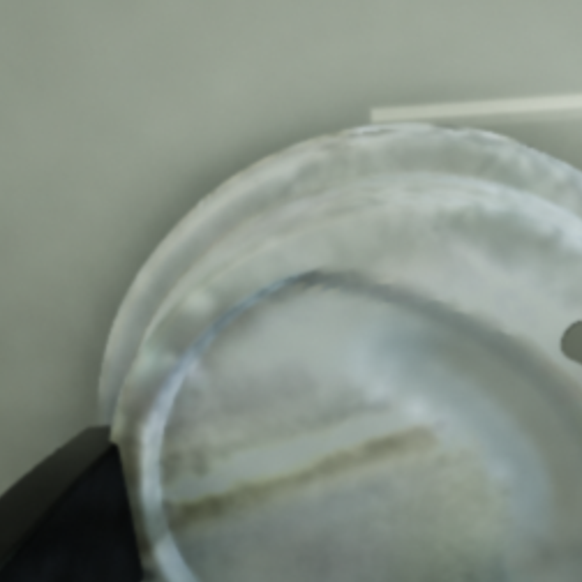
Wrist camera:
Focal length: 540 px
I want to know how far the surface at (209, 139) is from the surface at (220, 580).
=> 64 mm
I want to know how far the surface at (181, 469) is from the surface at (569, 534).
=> 55 mm
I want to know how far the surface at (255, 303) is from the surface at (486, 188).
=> 30 mm
